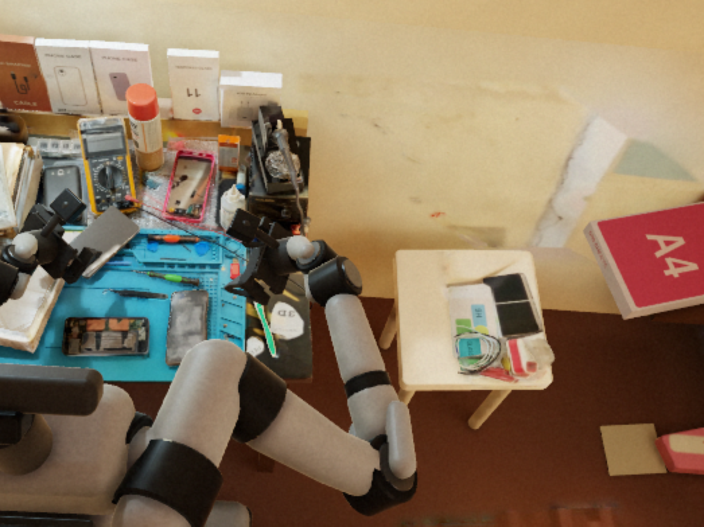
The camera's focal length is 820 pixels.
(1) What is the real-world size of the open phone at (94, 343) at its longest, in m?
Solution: 0.15
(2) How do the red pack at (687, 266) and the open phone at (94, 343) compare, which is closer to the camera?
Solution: open phone
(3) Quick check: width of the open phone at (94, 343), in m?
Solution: 0.07
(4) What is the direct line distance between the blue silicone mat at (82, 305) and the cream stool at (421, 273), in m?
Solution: 0.81
